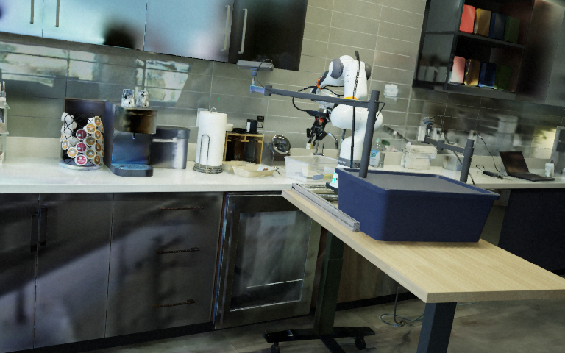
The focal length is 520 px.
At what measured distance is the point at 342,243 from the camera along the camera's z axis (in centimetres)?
265.1

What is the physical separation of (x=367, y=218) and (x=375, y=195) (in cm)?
11.0

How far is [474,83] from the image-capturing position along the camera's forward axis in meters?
3.796

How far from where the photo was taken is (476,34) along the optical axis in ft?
12.122

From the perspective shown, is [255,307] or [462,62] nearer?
[255,307]

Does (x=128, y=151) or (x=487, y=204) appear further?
(x=128, y=151)

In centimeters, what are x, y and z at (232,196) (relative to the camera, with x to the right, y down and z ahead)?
(-25.1, 10.1, 260.2)

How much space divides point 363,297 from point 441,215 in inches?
60.67

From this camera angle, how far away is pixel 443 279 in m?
1.586

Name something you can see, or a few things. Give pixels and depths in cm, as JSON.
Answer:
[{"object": "laptop", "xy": [500, 152], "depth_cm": 425.6}, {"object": "clear plastic bin", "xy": [313, 167], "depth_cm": 288.1}, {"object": "coffee machine", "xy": [135, 123], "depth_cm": 246.7}, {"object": "soap bottle", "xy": [377, 150], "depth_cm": 373.7}, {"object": "white paper towel roll", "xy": [217, 125], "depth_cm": 278.5}]

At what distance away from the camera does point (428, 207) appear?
74.48 inches

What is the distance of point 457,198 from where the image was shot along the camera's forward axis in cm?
192.1

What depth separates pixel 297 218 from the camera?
285.3 cm

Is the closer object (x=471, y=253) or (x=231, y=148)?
(x=471, y=253)

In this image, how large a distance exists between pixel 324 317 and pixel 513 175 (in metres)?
2.296

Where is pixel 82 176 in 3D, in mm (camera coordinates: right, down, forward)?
(-916, 2, 2392)

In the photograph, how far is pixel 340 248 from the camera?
2.655m

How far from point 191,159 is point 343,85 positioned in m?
0.997
